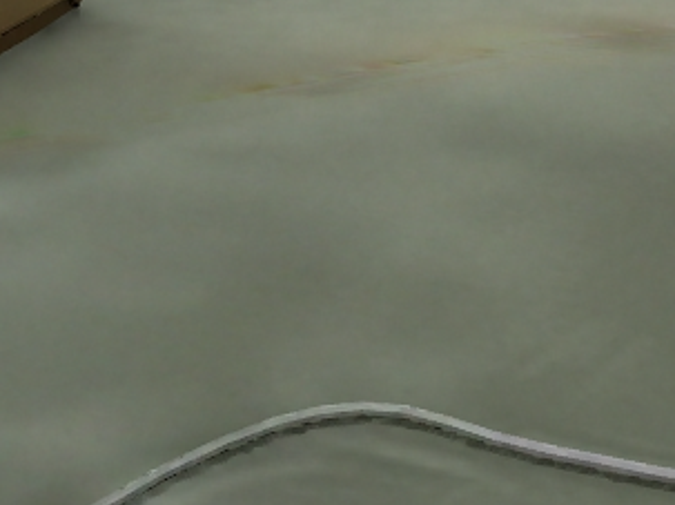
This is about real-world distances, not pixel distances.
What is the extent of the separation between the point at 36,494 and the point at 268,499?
0.04 m

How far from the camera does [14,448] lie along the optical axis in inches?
5.80

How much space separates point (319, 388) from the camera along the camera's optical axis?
0.16 meters

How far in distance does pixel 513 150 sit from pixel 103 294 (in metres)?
0.14

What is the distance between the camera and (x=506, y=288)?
18.1cm

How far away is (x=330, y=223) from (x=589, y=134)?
0.356ft

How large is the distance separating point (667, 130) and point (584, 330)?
0.12m

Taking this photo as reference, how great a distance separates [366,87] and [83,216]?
12.8 cm

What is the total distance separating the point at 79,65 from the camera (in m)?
0.31

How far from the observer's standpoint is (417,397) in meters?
0.15

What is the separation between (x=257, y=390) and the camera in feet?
0.52

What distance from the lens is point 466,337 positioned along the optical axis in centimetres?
16.8

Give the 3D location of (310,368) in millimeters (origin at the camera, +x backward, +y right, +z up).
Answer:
(-162, -6, -27)

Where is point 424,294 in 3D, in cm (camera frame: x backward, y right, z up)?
(-18.1, 2.3, -1.1)

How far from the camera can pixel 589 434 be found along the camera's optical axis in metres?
0.14

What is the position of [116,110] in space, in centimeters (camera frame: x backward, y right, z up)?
(-27.5, -8.5, 5.6)

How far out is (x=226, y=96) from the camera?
28.2cm

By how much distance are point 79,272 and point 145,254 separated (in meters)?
0.02
